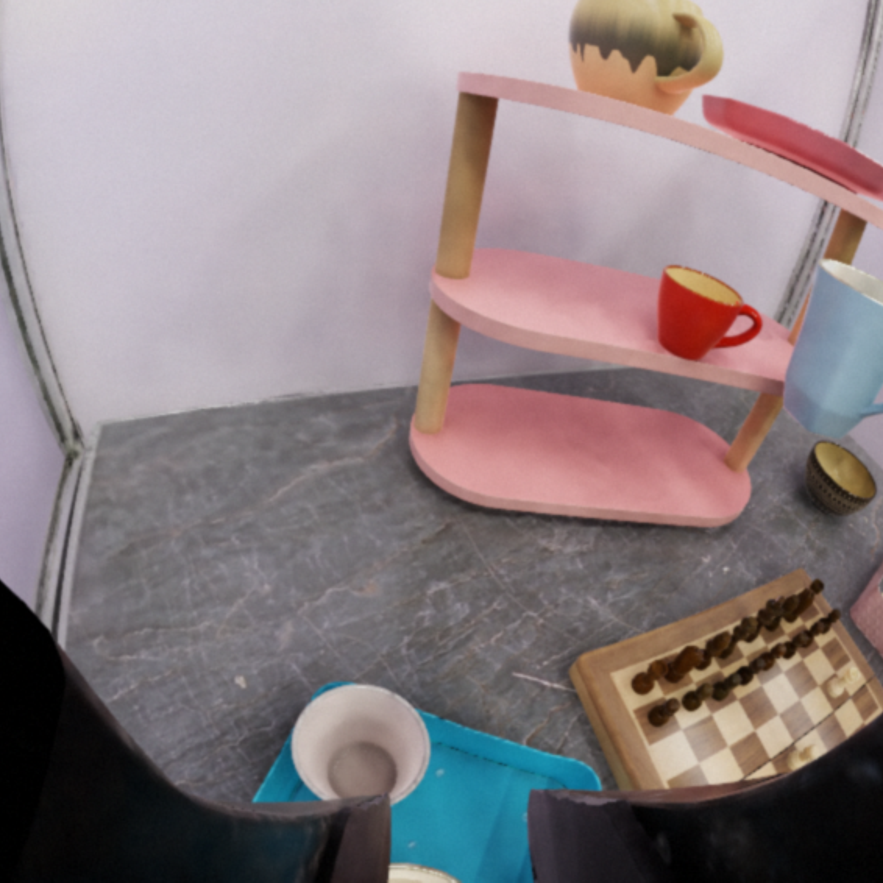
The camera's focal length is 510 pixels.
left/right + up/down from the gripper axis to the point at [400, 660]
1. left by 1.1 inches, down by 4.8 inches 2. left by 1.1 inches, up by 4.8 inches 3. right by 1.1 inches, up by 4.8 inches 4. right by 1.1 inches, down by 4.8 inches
1
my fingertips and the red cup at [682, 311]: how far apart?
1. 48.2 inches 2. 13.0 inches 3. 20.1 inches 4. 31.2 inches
2
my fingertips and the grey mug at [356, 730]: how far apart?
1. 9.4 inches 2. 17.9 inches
1
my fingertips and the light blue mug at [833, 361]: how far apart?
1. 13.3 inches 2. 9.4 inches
1
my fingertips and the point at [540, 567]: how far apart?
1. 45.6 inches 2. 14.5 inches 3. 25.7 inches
2
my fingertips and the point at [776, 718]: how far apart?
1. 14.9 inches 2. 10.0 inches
1
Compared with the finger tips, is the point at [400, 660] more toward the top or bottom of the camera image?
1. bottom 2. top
2
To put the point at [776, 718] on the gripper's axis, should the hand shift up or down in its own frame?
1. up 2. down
2
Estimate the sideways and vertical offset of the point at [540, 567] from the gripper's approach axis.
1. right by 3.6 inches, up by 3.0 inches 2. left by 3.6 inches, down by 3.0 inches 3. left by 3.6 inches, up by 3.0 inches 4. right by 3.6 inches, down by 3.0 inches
4
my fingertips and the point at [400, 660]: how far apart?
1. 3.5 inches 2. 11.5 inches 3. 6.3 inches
2
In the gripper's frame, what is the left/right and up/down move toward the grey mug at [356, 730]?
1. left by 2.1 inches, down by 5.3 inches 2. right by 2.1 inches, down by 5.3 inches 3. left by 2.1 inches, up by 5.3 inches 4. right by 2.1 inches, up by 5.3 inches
1
